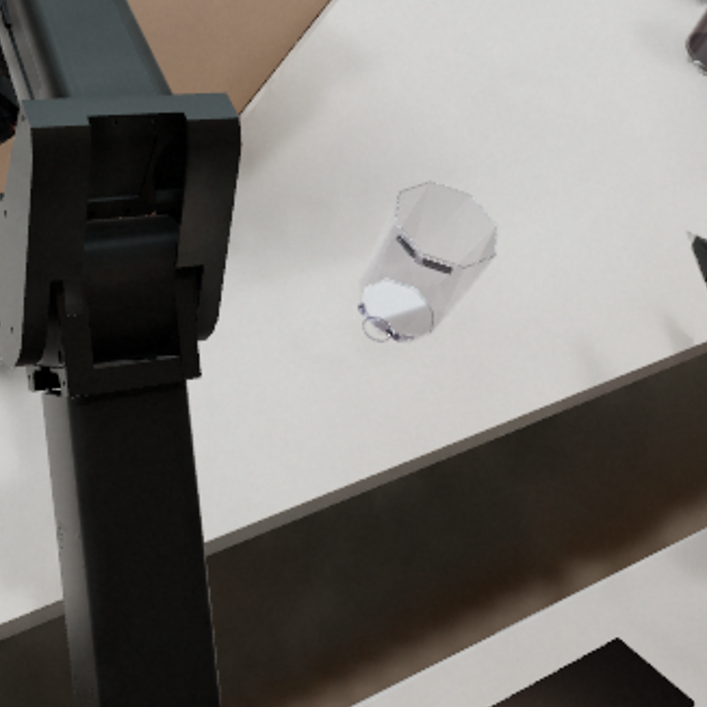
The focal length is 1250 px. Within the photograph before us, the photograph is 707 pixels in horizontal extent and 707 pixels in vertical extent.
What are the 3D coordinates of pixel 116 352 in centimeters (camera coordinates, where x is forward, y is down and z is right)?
(51.1, -0.1, -9.7)

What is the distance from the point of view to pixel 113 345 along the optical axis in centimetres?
50.6

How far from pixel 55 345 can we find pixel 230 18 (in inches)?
19.74

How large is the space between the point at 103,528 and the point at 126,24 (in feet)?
0.667

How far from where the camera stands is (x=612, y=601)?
86.9 centimetres

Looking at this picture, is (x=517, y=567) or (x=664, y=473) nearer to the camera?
(x=517, y=567)

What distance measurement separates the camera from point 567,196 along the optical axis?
43.99 inches

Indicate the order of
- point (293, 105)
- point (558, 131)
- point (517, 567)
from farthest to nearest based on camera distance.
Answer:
1. point (517, 567)
2. point (558, 131)
3. point (293, 105)

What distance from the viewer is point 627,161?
1179mm

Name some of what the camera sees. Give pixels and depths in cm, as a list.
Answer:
- clear cup (404,289): 89.0 cm

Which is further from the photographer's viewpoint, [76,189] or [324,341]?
[324,341]

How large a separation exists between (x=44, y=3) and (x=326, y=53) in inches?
25.89

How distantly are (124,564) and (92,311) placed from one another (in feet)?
0.336

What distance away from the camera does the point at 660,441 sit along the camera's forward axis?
6.692 feet

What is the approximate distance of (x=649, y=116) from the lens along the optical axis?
123.8 centimetres

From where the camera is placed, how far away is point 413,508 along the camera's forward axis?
5.899 feet

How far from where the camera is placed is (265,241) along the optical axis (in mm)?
961

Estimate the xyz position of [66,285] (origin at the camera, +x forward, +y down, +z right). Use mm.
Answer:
(506, -28, -117)
